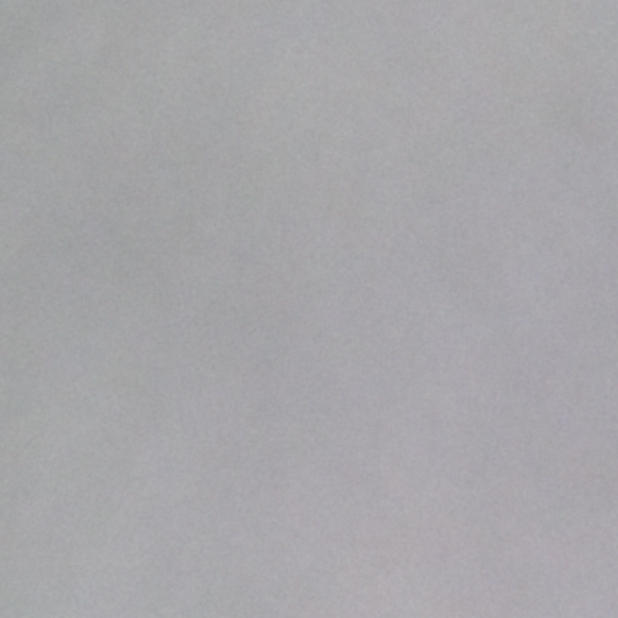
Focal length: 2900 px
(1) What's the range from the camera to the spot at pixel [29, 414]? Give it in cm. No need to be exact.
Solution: About 48 cm
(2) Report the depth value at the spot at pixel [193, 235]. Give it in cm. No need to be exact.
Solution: About 47 cm
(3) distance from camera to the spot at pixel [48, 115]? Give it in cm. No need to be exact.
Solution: About 49 cm
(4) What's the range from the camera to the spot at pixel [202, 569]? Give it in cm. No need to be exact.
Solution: About 45 cm
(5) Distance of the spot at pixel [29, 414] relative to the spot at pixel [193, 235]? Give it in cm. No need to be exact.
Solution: About 4 cm
